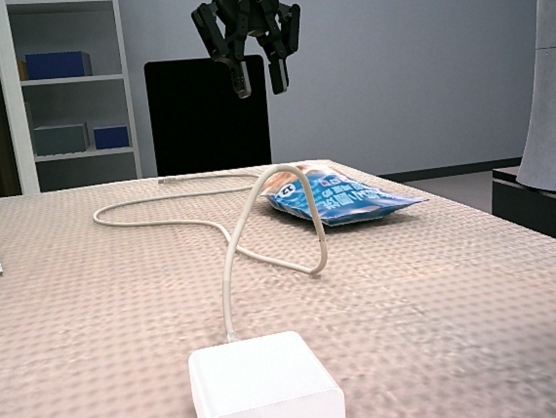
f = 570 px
In this photo, of point 337,184 and the white cable located at 226,308, the one closer to the camera is the white cable located at 226,308.
The distance between the lens and the blue snack bag located at 354,200 is 507 millimeters.
For point 123,206 versus point 336,212, the deeper object is point 123,206.
The range from the camera to point 532,261 is 386 millimeters.
Point 548,384 appears at a camera distance of 239 millimeters.
Point 269,404 is at a depth of 194 millimeters.
The white cable located at 226,308 lies at a distance from the blue snack bag located at 354,200 of about 246 millimeters.
